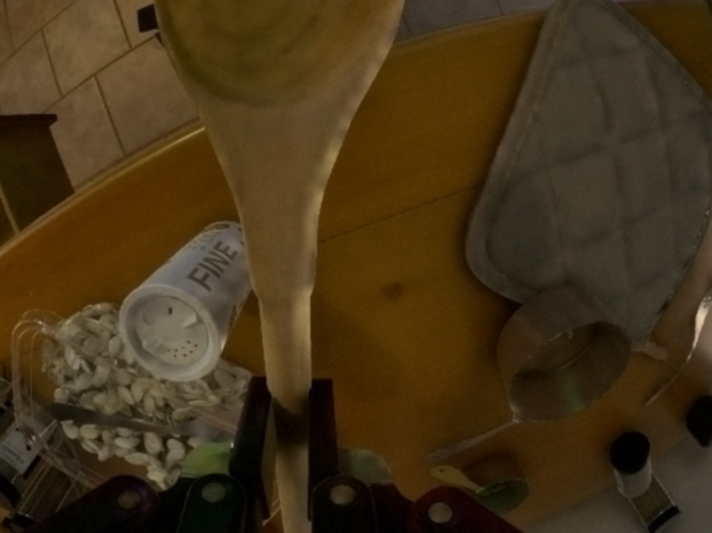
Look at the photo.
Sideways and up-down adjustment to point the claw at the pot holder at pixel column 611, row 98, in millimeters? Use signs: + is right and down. [181, -113]
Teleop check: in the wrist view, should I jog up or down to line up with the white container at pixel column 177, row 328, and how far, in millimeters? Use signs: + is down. -11
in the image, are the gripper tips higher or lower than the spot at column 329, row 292 lower
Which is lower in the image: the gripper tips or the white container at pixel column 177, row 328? the gripper tips
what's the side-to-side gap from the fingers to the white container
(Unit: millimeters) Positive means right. -42
